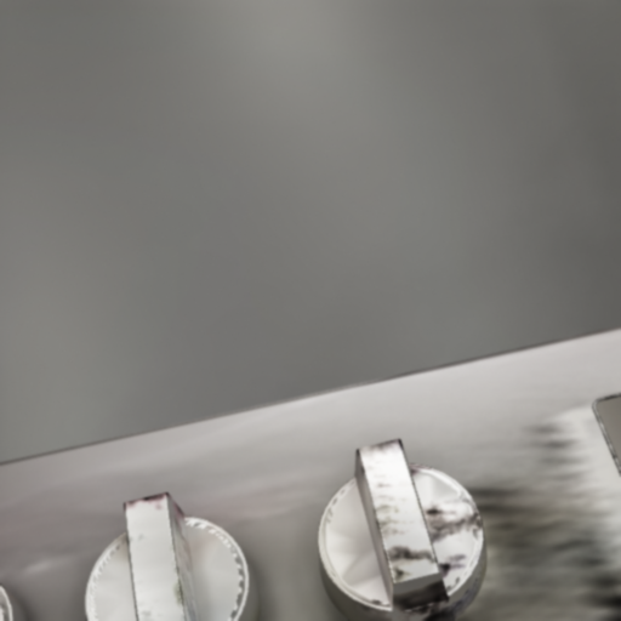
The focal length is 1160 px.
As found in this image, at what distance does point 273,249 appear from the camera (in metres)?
1.43

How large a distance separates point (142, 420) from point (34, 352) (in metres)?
0.16

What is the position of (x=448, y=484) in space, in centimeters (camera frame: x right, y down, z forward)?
(4.1, 5.2, 34.8)

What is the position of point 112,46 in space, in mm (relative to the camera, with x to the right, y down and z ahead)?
(-267, -356, 1563)

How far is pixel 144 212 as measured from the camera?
1462 mm

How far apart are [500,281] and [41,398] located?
56.5 cm

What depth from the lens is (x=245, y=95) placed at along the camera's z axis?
1.52m

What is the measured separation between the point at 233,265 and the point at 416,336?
0.24 meters

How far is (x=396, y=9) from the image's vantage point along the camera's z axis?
5.099ft

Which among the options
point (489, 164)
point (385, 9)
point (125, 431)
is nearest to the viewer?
point (125, 431)

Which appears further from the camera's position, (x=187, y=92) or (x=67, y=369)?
(x=187, y=92)

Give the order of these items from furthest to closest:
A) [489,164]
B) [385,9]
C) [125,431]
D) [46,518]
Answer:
[385,9], [489,164], [125,431], [46,518]

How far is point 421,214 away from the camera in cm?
143.5

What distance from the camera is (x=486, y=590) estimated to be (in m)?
0.34

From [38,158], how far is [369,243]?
1.469 feet

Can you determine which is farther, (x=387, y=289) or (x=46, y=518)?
(x=387, y=289)

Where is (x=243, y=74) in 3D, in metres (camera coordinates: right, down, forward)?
(-0.089, -0.312, 1.531)

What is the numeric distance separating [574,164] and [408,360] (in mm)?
334

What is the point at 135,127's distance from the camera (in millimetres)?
1511

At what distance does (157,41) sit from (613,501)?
130.9cm

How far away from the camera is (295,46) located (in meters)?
1.54

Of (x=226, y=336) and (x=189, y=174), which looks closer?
(x=226, y=336)

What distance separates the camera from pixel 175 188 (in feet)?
4.83
